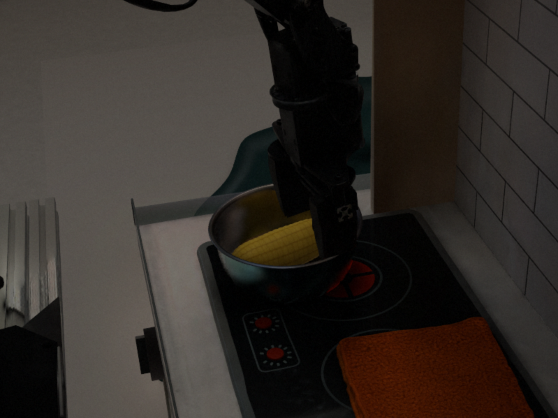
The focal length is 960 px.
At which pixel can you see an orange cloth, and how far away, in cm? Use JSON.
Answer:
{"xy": [464, 375], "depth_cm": 62.9}

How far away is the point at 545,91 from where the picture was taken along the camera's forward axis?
2.074 feet

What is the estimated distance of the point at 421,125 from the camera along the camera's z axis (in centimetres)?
79.1

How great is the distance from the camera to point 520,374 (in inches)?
25.10

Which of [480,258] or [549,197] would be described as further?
[480,258]

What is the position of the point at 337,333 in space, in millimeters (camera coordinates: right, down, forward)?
(42, 89, 683)

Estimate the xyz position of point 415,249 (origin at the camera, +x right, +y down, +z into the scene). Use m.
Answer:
(0.109, 0.033, 0.769)

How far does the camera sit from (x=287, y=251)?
72.9cm

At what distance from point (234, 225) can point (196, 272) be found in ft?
0.156

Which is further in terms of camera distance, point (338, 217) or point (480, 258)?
point (480, 258)

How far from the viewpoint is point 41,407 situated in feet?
1.820

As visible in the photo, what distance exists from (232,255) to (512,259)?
215 millimetres

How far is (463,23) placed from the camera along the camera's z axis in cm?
75.3

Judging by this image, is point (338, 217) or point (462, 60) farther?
point (462, 60)

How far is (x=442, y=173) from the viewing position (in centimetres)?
81.9

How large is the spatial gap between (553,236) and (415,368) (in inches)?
5.18

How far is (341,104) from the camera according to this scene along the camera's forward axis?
60.2 cm

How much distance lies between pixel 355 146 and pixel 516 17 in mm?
151
